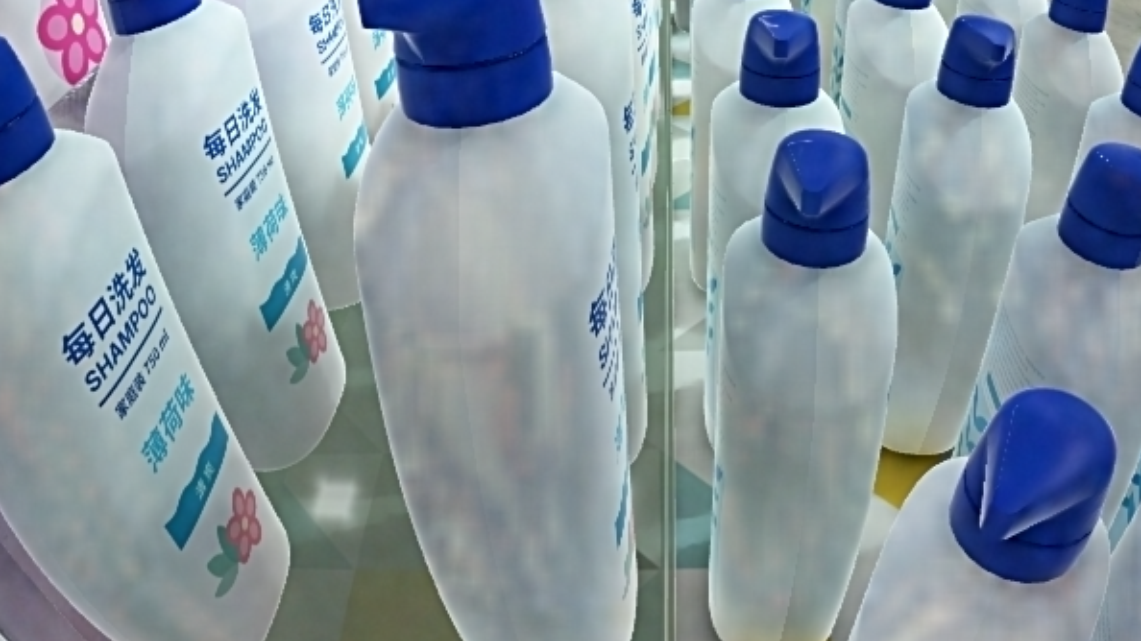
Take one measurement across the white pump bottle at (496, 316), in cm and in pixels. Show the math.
Physical span ~ 6.3 cm
Endpoints: (365, 325), (620, 309)
Span in the image = sqrt((620 - 365)**2 + (325 - 309)**2) = 256 px
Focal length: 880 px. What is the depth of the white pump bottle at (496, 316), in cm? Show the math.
Distance = focal length * physical span / span in the image = 880 * 6.3 / 256 = 21.7 cm
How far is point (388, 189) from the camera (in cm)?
18.9
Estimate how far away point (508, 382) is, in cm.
19.5
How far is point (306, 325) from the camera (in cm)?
36.6
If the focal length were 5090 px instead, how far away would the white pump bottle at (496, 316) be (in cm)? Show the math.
Distance = focal length * physical span / span in the image = 5090 * 6.3 / 256 = 125.3 cm
